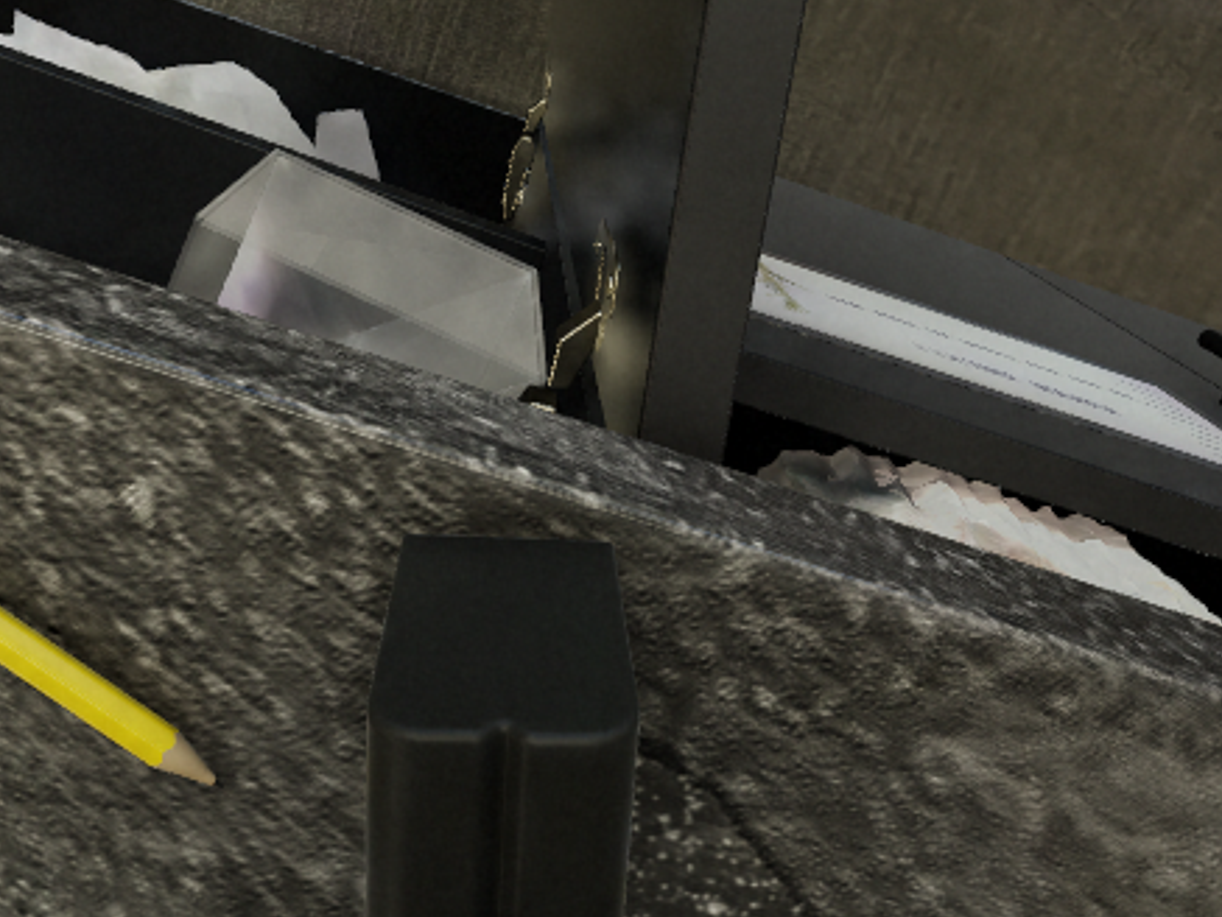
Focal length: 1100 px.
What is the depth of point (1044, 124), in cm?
103.2
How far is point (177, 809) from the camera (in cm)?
22.3
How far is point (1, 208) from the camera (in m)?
0.571
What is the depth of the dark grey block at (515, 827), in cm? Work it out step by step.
Actual size ≈ 3.8 cm
Opposite edges: (366, 824), (631, 830)
Size in pixels = √((631 - 366)² + (830 - 824)²) = 265 px
Distance from the camera = focal length · actual size / size in pixels = 1100 · 3.8 / 265 = 15.8 cm
